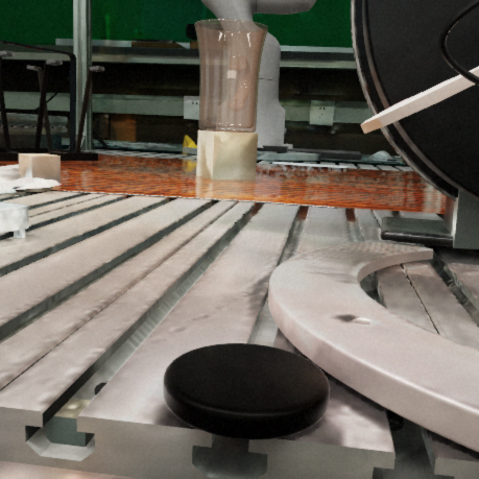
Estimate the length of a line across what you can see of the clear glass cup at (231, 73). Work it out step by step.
Actual size ≈ 12.9 cm
Edges: (231, 20), (231, 132)
Size in pixels = 132 - 20 = 112 px
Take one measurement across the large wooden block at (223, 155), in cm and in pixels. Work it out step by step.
Actual size ≈ 8.0 cm
Edges: (197, 154), (256, 157)
Size in pixels = √((256 - 197)² + (157 - 154)²) = 59 px
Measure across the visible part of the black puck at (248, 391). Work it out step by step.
Actual size ≈ 3.9 cm
Edges: (163, 391), (329, 391)
Size in pixels = 329 - 163 = 166 px
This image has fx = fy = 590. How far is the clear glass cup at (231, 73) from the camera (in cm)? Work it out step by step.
Distance = focal length × actual size / size in pixels = 590 × 12.9 / 112 = 68.0 cm
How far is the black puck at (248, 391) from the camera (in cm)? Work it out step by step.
Distance = focal length × actual size / size in pixels = 590 × 3.9 / 166 = 13.9 cm
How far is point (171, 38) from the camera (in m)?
2.217
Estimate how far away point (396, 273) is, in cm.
28.8
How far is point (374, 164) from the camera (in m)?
1.575
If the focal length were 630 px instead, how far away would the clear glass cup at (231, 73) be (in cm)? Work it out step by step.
Distance = focal length × actual size / size in pixels = 630 × 12.9 / 112 = 72.6 cm
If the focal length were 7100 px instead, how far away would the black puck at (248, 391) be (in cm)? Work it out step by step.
Distance = focal length × actual size / size in pixels = 7100 × 3.9 / 166 = 166.8 cm
